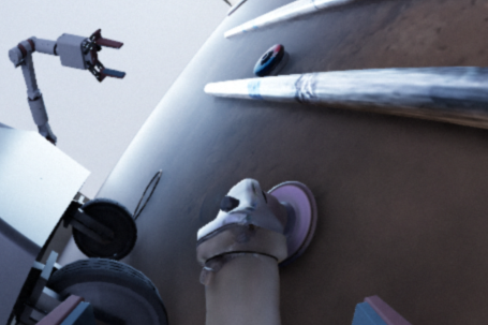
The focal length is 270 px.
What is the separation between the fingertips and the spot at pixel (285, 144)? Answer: 31.5 centimetres
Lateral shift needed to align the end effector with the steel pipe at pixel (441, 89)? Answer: right 15.8 centimetres
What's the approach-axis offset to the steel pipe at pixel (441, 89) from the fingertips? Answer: 7.5 centimetres
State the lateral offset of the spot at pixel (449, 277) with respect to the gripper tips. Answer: right 14.0 centimetres
